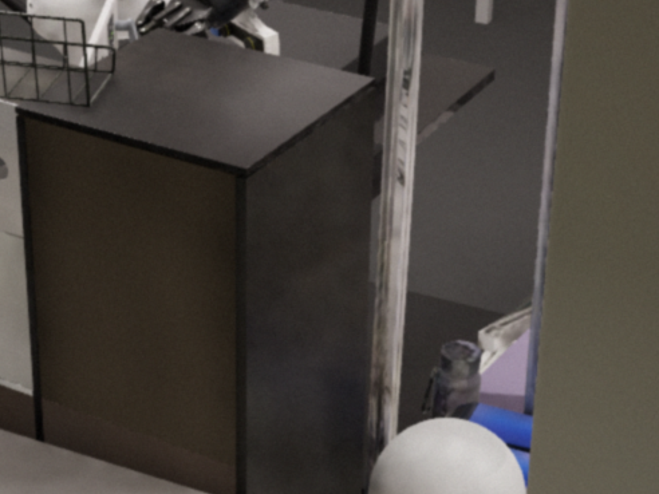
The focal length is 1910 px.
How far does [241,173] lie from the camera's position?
1989 millimetres

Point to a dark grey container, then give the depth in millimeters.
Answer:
(464, 379), 3182 millimeters

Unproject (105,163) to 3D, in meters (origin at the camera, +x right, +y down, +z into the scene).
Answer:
(-0.245, -0.091, 2.083)

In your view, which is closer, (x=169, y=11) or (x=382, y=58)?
(x=169, y=11)

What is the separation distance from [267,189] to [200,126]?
10.9cm

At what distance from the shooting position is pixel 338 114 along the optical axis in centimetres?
214.0

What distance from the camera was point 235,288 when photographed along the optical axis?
2.062 meters

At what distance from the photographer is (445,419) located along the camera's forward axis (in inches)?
90.41

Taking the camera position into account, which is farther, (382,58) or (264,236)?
(382,58)

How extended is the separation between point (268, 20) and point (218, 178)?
2022 mm

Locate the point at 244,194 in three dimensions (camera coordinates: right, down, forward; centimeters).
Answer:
(-8.9, -5.5, 199.9)

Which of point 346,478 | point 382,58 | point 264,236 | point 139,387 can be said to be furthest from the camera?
point 382,58

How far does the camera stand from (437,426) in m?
2.275

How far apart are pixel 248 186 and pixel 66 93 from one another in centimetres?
28.3

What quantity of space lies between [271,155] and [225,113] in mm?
111

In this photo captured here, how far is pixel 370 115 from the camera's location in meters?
2.214

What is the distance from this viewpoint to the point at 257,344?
2.110 m

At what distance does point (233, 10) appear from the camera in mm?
2496
